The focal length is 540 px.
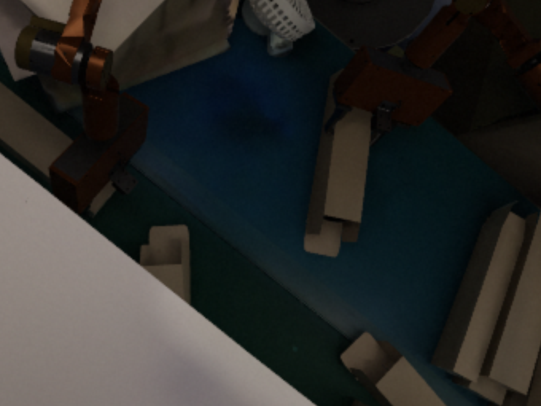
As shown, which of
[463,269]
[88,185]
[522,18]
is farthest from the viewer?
[522,18]

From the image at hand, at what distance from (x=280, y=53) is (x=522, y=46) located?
14.58 inches

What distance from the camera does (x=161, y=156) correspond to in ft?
2.890

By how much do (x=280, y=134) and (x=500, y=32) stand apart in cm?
36.5

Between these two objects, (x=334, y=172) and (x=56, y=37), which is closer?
(x=56, y=37)

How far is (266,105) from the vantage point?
94.4 cm

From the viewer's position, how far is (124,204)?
2.832 ft

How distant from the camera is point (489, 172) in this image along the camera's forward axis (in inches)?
42.00

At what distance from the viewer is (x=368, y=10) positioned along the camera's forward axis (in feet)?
5.121

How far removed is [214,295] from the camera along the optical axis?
0.896m

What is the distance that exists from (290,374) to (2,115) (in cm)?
62.1

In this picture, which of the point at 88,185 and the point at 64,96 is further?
the point at 64,96

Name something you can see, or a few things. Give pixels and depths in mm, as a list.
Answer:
- long carton (482, 293): 960 mm
- large carton (145, 51): 794 mm

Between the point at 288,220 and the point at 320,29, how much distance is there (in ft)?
1.170

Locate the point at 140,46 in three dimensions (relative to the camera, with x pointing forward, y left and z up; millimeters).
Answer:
(760, 190, 228)

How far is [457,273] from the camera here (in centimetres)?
102.7

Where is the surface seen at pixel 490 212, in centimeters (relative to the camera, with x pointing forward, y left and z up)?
(106.0, -40.3, -1.5)

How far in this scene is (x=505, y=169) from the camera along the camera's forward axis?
126.1cm
